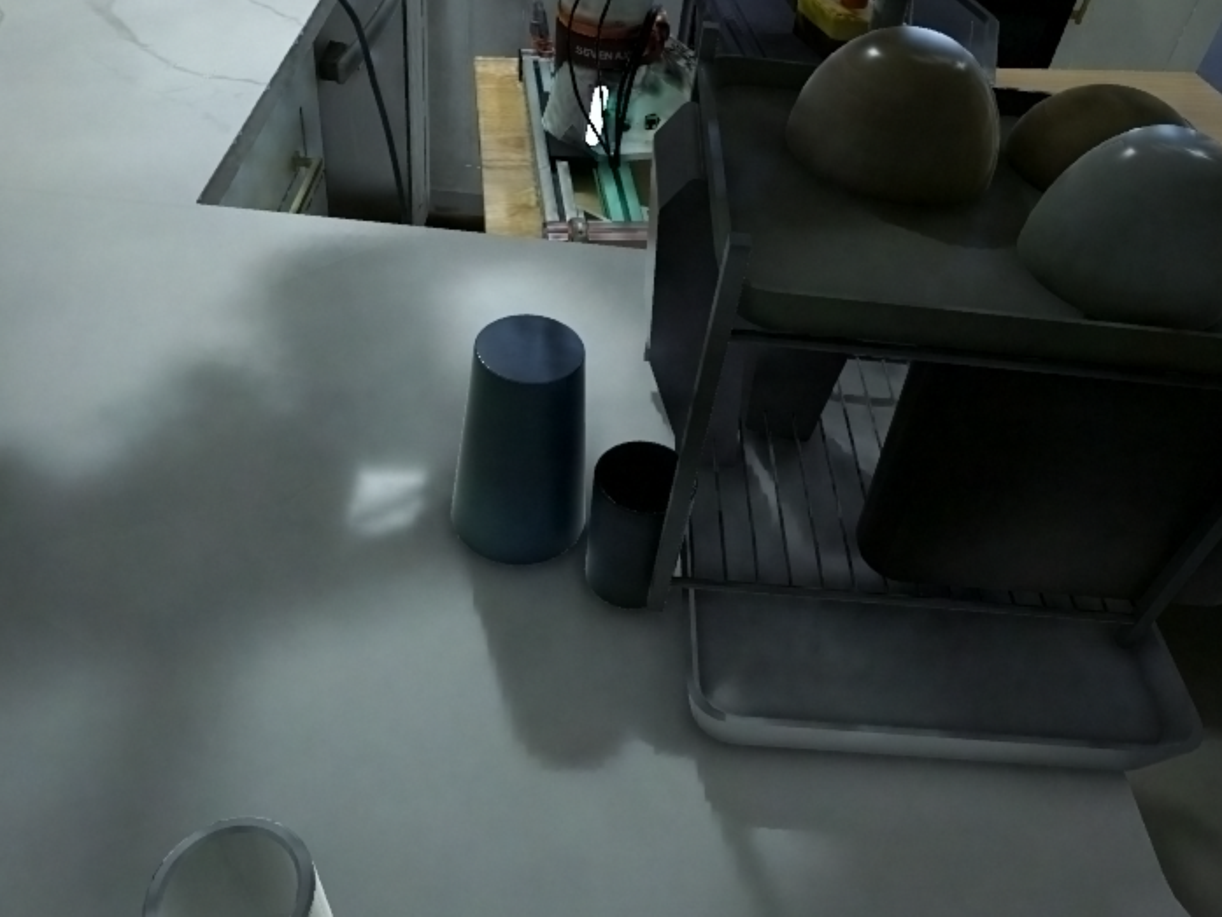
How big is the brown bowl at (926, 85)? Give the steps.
Actual size: about 10.1 cm
Edge pixels: (806, 83), (999, 147)
Size in pixels = sqrt((999 - 806)^2 + (147 - 83)^2) = 203 px
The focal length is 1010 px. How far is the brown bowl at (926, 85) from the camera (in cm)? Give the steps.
Distance from the camera = focal length * actual size / size in pixels = 1010 * 10.1 / 203 = 50.3 cm
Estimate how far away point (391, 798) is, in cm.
48.8
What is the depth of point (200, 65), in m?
1.010
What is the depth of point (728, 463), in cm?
65.4
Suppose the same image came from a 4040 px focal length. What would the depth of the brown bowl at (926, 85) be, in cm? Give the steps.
Distance from the camera = focal length * actual size / size in pixels = 4040 * 10.1 / 203 = 201.0 cm
